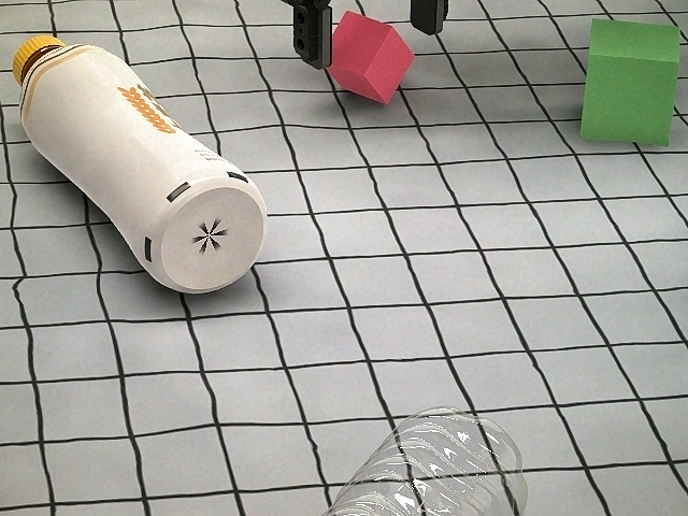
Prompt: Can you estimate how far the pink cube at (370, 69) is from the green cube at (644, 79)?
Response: 0.15 metres

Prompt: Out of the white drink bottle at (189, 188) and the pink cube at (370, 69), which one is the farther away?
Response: the pink cube

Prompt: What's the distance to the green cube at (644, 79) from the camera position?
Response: 1.20 metres

